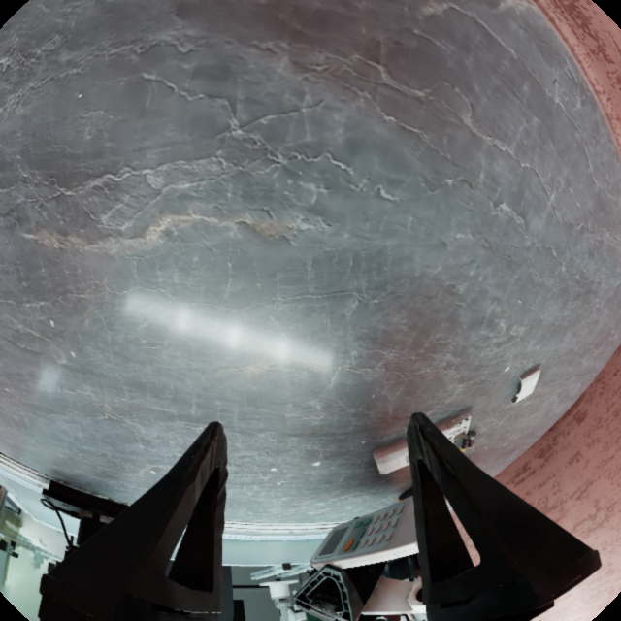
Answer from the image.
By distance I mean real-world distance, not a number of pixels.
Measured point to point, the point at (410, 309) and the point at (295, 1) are 0.202 meters apart.
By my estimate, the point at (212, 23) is 0.082 meters from the camera.
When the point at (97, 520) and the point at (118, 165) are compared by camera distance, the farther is the point at (97, 520).
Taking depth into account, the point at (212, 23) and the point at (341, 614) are 0.423 meters apart.
